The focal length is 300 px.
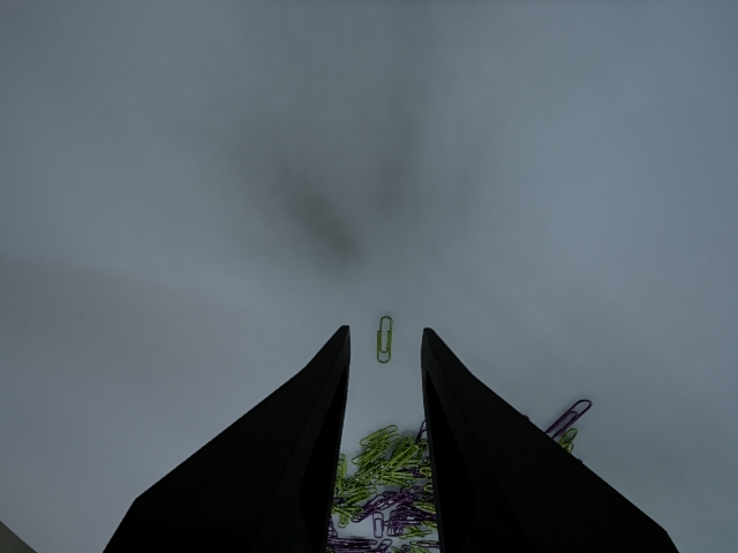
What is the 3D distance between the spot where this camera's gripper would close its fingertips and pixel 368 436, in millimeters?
123

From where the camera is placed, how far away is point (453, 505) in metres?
0.08

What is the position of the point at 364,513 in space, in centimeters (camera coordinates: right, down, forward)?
(-0.3, 20.1, 25.8)

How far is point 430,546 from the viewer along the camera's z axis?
26.5 centimetres

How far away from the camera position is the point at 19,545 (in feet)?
1.06

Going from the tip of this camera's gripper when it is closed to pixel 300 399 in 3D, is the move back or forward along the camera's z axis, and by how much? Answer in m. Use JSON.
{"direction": "back", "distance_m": 0.049}

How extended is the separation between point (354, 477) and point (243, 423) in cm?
20.8

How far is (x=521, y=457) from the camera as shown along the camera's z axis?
0.05 m

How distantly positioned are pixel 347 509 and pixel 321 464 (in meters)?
0.21

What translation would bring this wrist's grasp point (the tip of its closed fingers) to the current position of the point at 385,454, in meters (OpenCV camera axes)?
(0.005, 0.101, 0.099)

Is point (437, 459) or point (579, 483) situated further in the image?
point (437, 459)

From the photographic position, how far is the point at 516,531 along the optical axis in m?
0.04

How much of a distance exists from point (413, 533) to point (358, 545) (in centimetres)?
5.5

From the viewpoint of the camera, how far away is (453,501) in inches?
3.22

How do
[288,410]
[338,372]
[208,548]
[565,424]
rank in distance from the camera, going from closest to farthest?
[208,548]
[288,410]
[338,372]
[565,424]

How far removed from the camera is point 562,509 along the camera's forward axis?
4.1 cm

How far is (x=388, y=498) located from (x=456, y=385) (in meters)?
0.22

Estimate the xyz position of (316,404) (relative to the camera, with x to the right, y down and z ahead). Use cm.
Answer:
(-1.1, 2.7, 6.4)

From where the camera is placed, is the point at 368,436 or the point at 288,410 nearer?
the point at 288,410

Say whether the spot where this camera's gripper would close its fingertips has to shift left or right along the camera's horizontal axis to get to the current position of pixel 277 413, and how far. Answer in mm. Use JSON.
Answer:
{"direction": "left", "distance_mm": 24}

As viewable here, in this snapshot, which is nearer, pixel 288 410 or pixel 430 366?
pixel 288 410

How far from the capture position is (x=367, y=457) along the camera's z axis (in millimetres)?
213

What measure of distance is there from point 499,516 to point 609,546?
13 mm

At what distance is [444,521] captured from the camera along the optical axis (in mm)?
79

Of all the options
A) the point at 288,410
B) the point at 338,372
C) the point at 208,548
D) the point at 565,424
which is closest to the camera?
the point at 208,548

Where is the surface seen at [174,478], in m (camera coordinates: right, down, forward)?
(-0.029, 0.030, 0.045)
